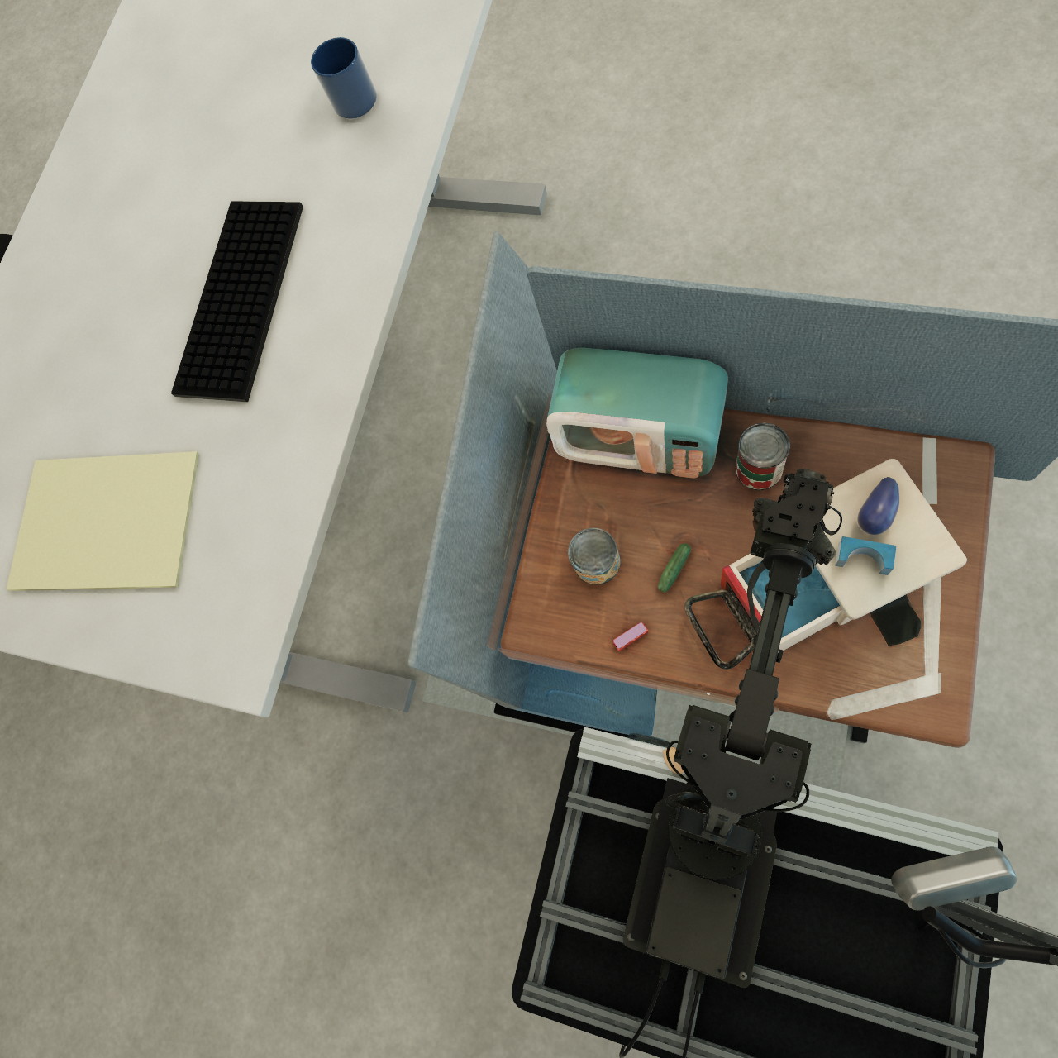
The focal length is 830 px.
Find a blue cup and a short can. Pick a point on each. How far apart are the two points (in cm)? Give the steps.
Blue cup: at (343, 67), depth ≈ 140.2 cm
Short can: at (593, 553), depth ≈ 110.2 cm
Offset across the image ≈ 90.4 cm
Depth offset = 140.2 - 110.2 = 30.0 cm
Total distance = √(offset across the image² + depth offset²) = √(90.4² + 30.0²) = 95.2 cm
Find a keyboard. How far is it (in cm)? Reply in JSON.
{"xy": [259, 271], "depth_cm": 132.9}
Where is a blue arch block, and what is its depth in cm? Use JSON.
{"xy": [885, 564], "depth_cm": 95.1}
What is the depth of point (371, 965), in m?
1.676
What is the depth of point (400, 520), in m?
1.968
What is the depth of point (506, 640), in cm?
114.1
